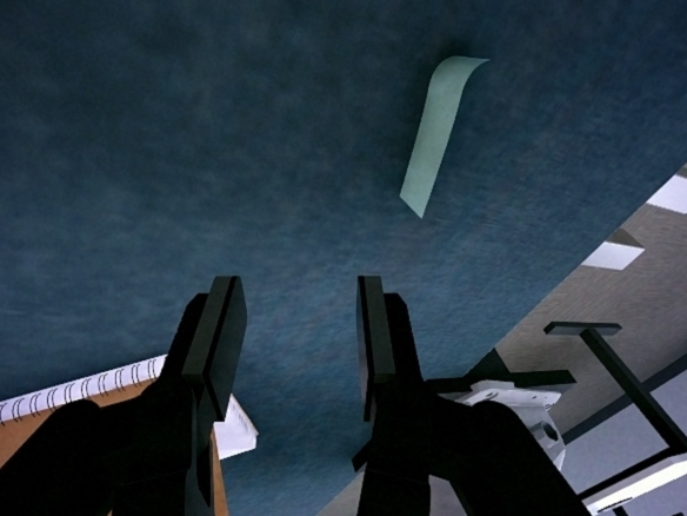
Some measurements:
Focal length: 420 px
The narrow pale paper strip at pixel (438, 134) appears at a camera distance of 0.17 m.
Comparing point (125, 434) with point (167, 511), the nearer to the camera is point (167, 511).
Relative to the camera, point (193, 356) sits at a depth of 0.10 m.
